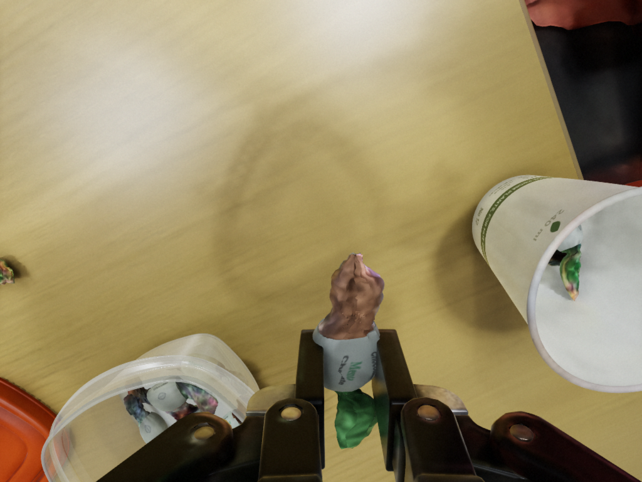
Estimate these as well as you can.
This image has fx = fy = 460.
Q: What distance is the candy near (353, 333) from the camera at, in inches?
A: 5.2 inches
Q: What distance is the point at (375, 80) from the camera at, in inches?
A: 10.0 inches
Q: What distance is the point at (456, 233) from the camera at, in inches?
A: 11.2 inches
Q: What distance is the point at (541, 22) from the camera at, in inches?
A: 19.3 inches
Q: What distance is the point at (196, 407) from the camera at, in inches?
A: 11.8 inches
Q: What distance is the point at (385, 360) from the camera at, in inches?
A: 4.9 inches
